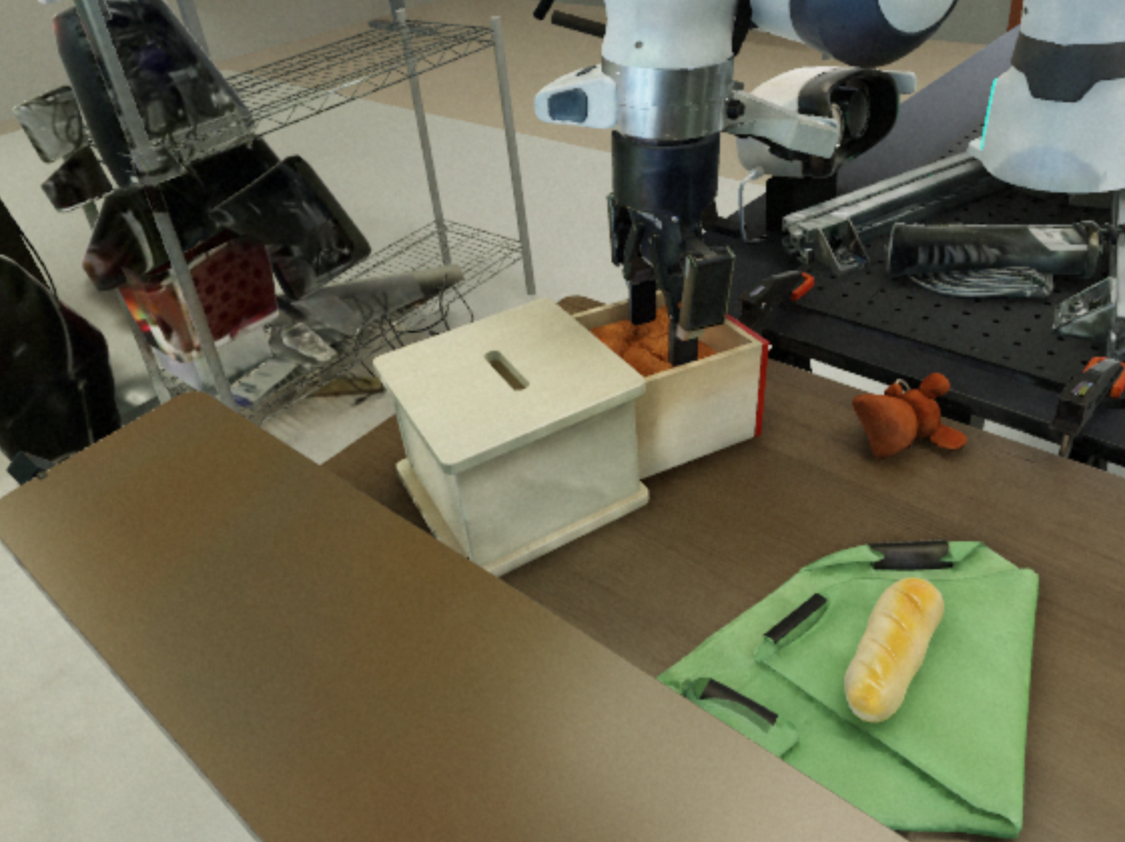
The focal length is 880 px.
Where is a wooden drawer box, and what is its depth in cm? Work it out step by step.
Location: (494, 389)
Edge pixels: (482, 318), (563, 544)
Size in the image = √((563 − 482)² + (544 − 318)²) = 240 px
Real size ≈ 18.0 cm
Depth = focal length × real size / size in the image = 880 × 18.0 / 240 = 66.0 cm
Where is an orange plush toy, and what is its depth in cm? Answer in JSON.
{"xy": [887, 436], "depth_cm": 64.8}
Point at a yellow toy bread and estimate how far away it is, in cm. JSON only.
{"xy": [885, 682], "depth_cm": 46.6}
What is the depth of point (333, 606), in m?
0.438
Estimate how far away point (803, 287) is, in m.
0.830
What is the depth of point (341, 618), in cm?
43.0
